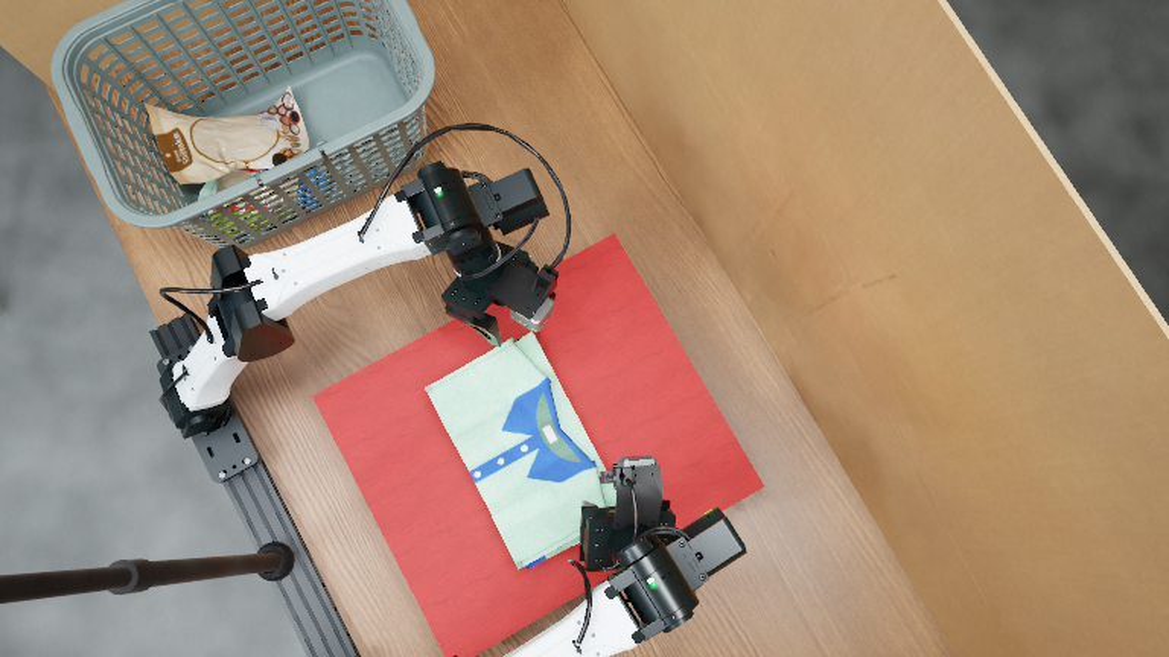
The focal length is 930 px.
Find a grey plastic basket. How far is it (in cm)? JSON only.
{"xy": [329, 95], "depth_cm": 146.8}
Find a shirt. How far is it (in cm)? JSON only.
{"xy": [542, 461], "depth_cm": 126.3}
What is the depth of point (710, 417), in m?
1.29
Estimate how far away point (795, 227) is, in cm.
108.0
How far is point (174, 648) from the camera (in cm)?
200.5
